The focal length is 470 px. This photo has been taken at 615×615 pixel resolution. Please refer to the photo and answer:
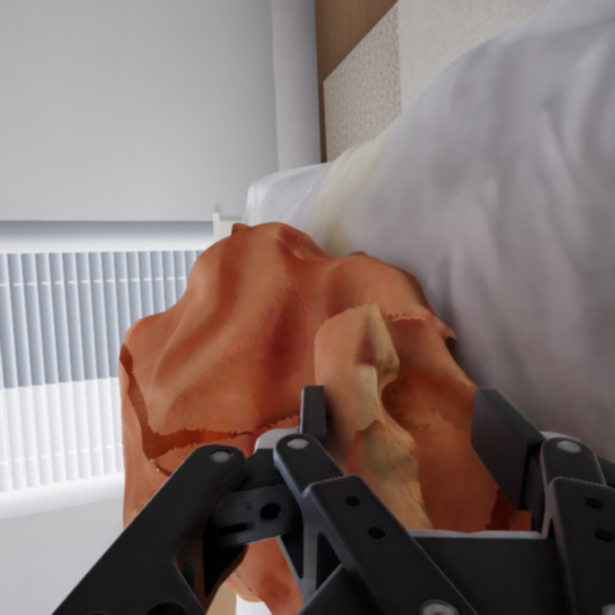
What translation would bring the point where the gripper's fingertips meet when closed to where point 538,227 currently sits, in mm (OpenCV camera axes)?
(55, -65, 8)

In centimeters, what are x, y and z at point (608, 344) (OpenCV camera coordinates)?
(9.9, 1.2, 15.5)

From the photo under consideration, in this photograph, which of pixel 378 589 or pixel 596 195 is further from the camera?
pixel 596 195

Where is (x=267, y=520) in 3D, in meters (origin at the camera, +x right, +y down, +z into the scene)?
(-0.010, 0.051, 0.113)

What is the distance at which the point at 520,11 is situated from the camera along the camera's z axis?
1.025 meters

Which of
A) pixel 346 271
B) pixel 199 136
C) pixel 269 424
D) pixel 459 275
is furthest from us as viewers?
pixel 199 136

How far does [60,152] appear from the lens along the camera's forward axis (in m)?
1.780

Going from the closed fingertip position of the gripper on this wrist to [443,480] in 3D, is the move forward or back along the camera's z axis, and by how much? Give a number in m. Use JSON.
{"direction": "forward", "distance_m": 0.025}

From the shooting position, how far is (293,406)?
26.5cm

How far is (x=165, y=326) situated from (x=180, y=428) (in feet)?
0.408

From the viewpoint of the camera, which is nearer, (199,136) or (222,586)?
(222,586)

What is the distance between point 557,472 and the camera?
106 millimetres

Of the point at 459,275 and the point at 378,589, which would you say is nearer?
the point at 378,589

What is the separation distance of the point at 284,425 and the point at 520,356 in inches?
5.11

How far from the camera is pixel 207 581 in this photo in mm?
103

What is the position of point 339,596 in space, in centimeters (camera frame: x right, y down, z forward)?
(0.5, 4.6, 7.6)

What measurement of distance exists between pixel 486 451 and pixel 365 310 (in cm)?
6.4

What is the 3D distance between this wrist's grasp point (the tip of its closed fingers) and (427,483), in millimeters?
43

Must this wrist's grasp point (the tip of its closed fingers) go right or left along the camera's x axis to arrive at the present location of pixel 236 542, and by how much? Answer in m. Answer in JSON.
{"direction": "left", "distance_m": 0.048}

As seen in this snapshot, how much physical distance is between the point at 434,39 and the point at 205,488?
148.3 centimetres

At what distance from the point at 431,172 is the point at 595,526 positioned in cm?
18.7

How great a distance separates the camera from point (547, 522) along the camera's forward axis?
0.098 m

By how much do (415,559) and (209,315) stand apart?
20.4 cm

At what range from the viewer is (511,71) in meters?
0.192

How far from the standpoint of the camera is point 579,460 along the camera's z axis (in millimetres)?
110

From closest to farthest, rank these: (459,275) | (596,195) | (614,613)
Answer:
(614,613) → (596,195) → (459,275)

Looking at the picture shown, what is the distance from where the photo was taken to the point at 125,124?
6.080ft
